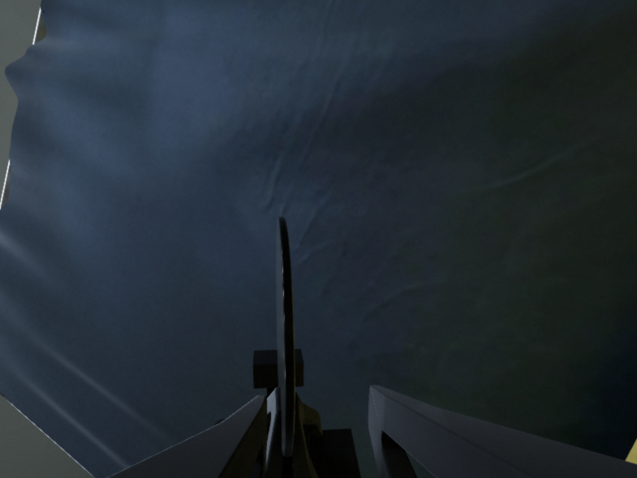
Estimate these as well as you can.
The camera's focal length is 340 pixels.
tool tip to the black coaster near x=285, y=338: 2.5 centimetres
